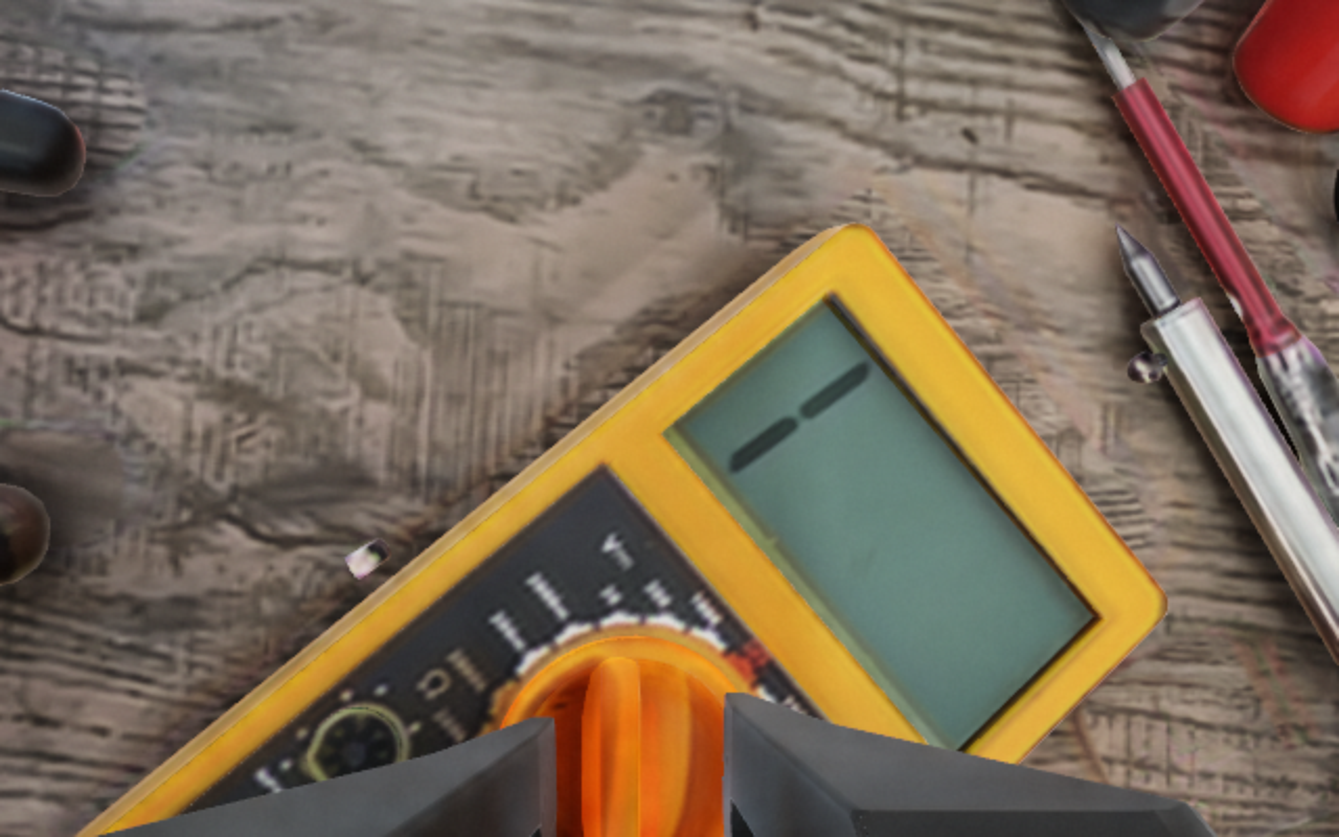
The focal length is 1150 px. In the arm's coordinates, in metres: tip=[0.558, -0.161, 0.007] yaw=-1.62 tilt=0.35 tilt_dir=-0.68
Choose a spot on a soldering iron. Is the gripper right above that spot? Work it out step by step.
Soldering iron: at (1266, 459)
Spot straight below the gripper: (634, 751)
Gap right in the picture ≈ 0.098 m
Gap up in the picture ≈ 0.036 m
Picture right, in the arm's axes = (cos(yaw), sin(yaw)) = (cos(-1.62), sin(-1.62)) = (-0.049, -0.999)
Picture up, in the arm's axes = (-sin(yaw), cos(yaw)) = (0.999, -0.049)
Move = gap right × picture right + gap up × picture up = 0.098 × (-0.049, -0.999) + 0.036 × (0.999, -0.049) = (0.031, -0.100) m
Target = tip + move = (0.558, -0.161) + (0.031, -0.100) = (0.589, -0.261) m
Distance to move = √(0.031² + (-0.100)²) = 0.105 m
Lined up (within 0.02 m)? 0.105 ≥ 0.02, so no
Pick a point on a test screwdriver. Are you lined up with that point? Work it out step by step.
Test screwdriver: at (1317, 438)
Spot straight below the gripper: (634, 751)
Gap right in the picture ≈ 0.110 m
Gap up in the picture ≈ 0.038 m
Picture right, in the arm's axes = (cos(yaw), sin(yaw)) = (cos(-1.62), sin(-1.62)) = (-0.049, -0.999)
Picture up, in the arm's axes = (-sin(yaw), cos(yaw)) = (0.999, -0.049)
Move = gap right × picture right + gap up × picture up = 0.110 × (-0.049, -0.999) + 0.038 × (0.999, -0.049) = (0.033, -0.112) m
Target = tip + move = (0.558, -0.161) + (0.033, -0.112) = (0.591, -0.273) m
Distance to move = √(0.033² + (-0.112)²) = 0.117 m
Lined up (within 0.02 m)? 0.117 ≥ 0.02, so no
